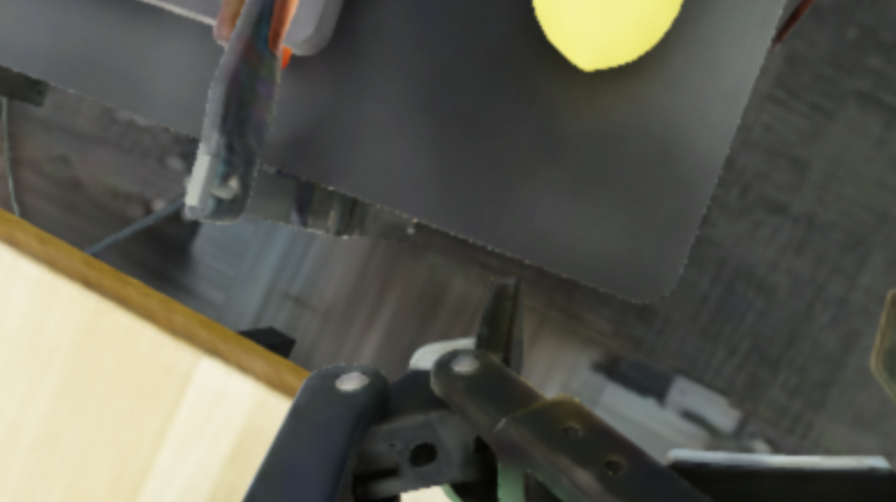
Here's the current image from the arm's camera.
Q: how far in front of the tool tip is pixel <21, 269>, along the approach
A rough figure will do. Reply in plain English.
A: 4 inches in the pointing direction.
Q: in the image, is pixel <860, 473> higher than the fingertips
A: No.
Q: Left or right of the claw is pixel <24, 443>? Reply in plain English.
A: Going by the photo, left.
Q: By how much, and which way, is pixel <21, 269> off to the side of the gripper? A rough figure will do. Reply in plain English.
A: Roughly 10 inches to the left for pixel <21, 269>.
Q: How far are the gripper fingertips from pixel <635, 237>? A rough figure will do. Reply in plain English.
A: About 3 inches.
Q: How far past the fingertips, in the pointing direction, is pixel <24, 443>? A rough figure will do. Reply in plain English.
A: 3 inches forward.
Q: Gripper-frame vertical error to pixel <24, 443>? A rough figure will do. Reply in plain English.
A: Just 4 inches down.
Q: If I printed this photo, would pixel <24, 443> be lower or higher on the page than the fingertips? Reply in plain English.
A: In the photo, pixel <24, 443> appears lower than the fingertips.
